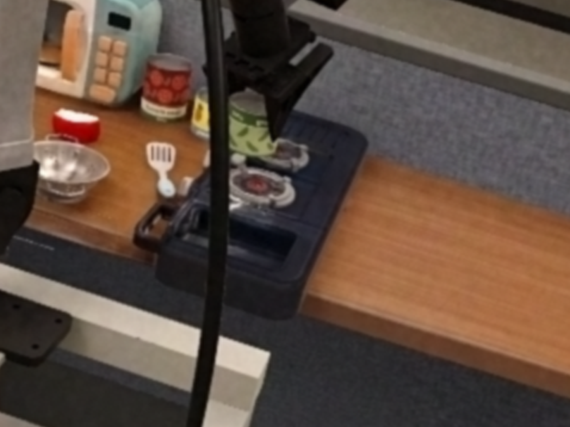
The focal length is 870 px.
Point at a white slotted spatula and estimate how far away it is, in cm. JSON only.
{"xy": [159, 167], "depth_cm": 106.5}
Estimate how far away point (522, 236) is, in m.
1.14
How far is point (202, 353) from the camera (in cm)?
53.7
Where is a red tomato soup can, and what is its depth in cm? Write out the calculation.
Location: (171, 92)
Edges: (160, 122), (168, 72)
Size in the image = √((168 − 160)² + (122 − 72)²) = 51 px
Actual size ≈ 7.1 cm
Distance = focal length × actual size ÷ size in the image = 870 × 7.1 ÷ 51 = 121.1 cm
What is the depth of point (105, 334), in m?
0.78
